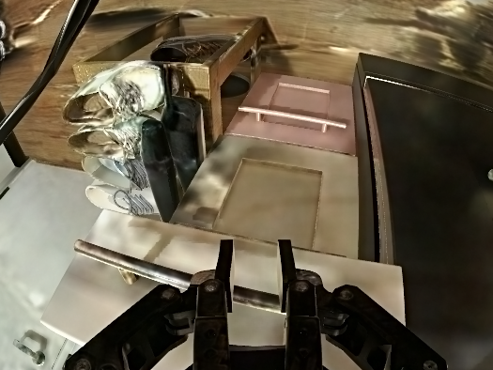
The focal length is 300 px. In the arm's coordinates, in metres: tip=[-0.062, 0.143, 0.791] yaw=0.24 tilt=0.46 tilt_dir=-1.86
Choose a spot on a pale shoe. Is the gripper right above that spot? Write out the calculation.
Pale shoe: pixel (112, 100)
Where the gripper would land: (320, 15)
Error right in the picture ≈ -0.282 m
Error up in the picture ≈ -0.043 m
Picture right, in the arm's axes = (cos(yaw), sin(yaw)) = (cos(0.24), sin(0.24)) = (0.971, 0.238)
Picture up, in the arm's axes = (-sin(yaw), cos(yaw)) = (-0.238, 0.971)
Move = error right × picture right + error up × picture up = -0.282 × (0.971, 0.238) + (-0.043) × (-0.238, 0.971) = (-0.264, -0.109) m
Target = tip + move = (-0.062, 0.143) + (-0.264, -0.109) = (-0.326, 0.034) m
Length of the move = √((-0.264)² + (-0.109)²) = 0.286 m
Lined up (within 0.02 m)? 0.286 ≥ 0.02, so no
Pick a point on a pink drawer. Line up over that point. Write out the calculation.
Pink drawer: pixel (324, 120)
Where the gripper would land: (320, 15)
Error right in the picture ≈ 0.038 m
Error up in the picture ≈ -0.128 m
Picture right, in the arm's axes = (cos(yaw), sin(yaw)) = (cos(0.24), sin(0.24)) = (0.971, 0.238)
Picture up, in the arm's axes = (-sin(yaw), cos(yaw)) = (-0.238, 0.971)
Move = error right × picture right + error up × picture up = 0.038 × (0.971, 0.238) + (-0.128) × (-0.238, 0.971) = (0.067, -0.115) m
Target = tip + move = (-0.062, 0.143) + (0.067, -0.115) = (0.005, 0.028) m
Length of the move = √(0.067² + (-0.115)²) = 0.133 m
Lined up already (within 0.02 m)? 0.133 ≥ 0.02, so no
